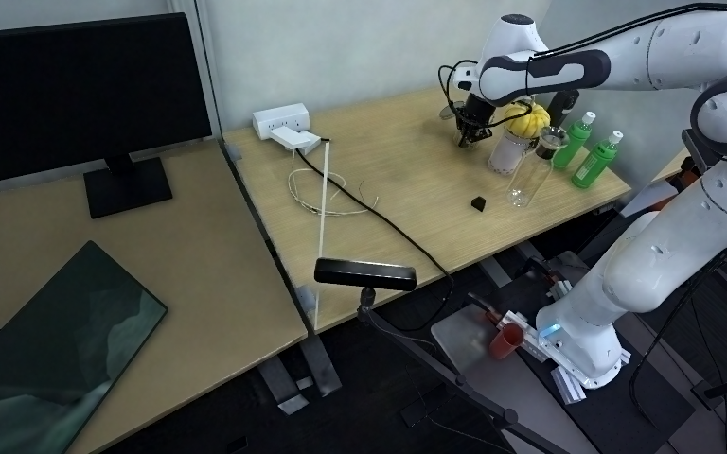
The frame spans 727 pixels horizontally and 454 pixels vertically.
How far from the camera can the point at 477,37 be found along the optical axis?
1570 millimetres

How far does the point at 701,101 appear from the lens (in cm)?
55.8

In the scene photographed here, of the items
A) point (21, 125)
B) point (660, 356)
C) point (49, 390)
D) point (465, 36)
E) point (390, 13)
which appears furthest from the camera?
point (465, 36)

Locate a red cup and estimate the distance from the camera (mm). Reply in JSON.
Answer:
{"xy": [502, 345], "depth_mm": 984}

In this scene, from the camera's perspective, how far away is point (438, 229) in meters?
1.163

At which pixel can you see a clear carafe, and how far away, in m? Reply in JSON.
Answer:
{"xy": [532, 174], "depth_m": 1.141}

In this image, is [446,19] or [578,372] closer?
[578,372]

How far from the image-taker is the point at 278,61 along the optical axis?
1.235 metres

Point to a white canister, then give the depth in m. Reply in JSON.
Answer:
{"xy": [513, 150], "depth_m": 1.254}

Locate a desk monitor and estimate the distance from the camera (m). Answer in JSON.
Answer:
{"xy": [48, 90], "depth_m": 0.854}

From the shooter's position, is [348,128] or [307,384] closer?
[348,128]

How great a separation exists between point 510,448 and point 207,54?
1260mm

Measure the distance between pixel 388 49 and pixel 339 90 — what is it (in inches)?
8.66

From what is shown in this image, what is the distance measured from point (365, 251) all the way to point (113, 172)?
727mm

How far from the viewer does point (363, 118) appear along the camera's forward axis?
4.683 ft

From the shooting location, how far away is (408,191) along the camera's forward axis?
123.9 centimetres

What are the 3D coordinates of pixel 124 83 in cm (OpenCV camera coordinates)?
(-54.3, -32.6, 91.6)

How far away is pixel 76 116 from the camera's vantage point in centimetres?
92.1

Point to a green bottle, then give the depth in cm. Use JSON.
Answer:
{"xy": [602, 150], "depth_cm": 122.9}

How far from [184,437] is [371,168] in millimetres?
1182

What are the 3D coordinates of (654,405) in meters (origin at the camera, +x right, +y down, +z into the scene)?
(0.724, 0.444, 1.002)

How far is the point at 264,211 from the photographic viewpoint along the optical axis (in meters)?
1.122
